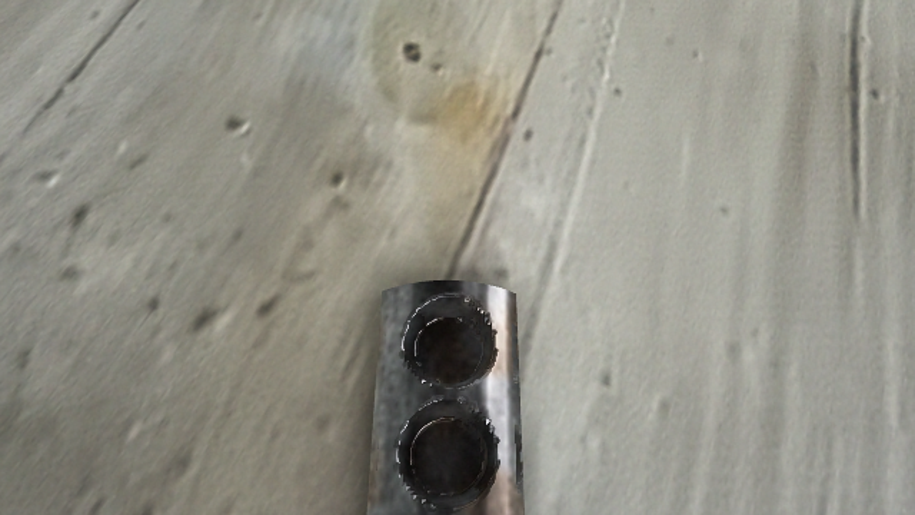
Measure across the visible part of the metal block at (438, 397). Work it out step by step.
True size ≈ 3.2 cm
Endpoints: (374, 397), (520, 397)
Size in pixels = 520 - 374 = 146 px
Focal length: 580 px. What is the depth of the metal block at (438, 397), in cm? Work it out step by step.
Depth = focal length × true size / size in pixels = 580 × 3.2 / 146 = 12.7 cm
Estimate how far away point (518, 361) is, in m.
0.131
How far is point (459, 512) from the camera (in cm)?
11.0
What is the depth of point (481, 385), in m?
0.122
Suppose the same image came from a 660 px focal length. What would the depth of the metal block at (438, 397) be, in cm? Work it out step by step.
Depth = focal length × true size / size in pixels = 660 × 3.2 / 146 = 14.5 cm
